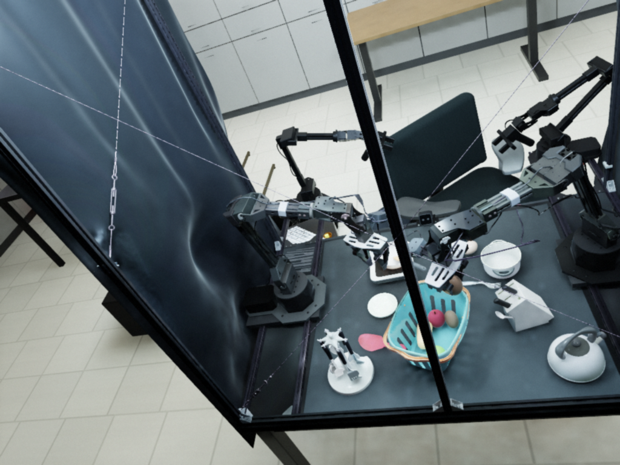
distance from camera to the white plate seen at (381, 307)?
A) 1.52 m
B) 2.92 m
A
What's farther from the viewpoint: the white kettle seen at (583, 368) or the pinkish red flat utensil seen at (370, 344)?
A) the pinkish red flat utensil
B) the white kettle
A
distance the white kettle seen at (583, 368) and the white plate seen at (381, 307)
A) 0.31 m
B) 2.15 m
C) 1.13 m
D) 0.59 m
D
